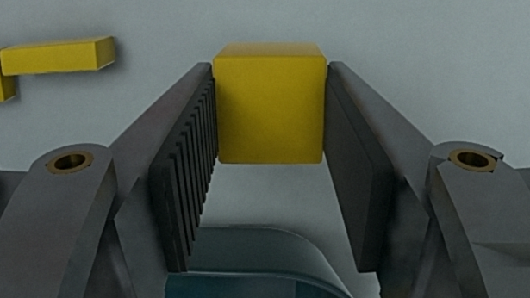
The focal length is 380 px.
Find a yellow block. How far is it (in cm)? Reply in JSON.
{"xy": [42, 53], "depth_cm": 14.9}
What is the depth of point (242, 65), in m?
0.093
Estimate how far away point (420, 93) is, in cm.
18.2
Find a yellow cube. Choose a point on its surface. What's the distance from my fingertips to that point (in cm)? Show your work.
Where the fingertips would meet: pixel (270, 98), depth: about 11.1 cm
Yellow cube: pixel (252, 131), depth: about 9.9 cm
Forward = object depth - fingertip depth = 9.9 - 11.1 = -1.2 cm
Right of the fingertips: about -0.4 cm
Down from the fingertips: about 0.9 cm
Total distance = sqrt(forward^2 + right^2 + down^2) = sqrt((-1.2)^2 + (-0.4)^2 + 0.9^2) = 1.6 cm
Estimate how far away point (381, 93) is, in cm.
18.2
